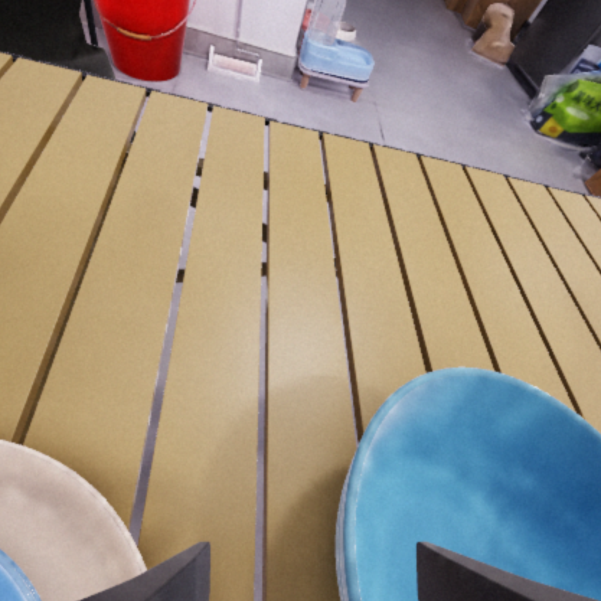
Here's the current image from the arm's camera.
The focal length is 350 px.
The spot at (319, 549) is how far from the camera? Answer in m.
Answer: Relative to the camera, the spot at (319, 549) sits at a depth of 0.166 meters.
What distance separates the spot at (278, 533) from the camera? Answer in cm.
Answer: The z-distance from the camera to the spot at (278, 533) is 16.4 centimeters.
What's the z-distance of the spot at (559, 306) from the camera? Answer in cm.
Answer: The spot at (559, 306) has a depth from the camera of 31.4 centimeters.
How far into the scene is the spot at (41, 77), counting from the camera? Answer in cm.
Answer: The spot at (41, 77) has a depth from the camera of 28.0 centimeters.
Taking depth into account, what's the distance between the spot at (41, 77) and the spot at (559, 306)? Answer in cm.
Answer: The direct distance between the spot at (41, 77) and the spot at (559, 306) works out to 47.9 centimeters.
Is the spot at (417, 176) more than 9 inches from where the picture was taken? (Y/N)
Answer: Y.
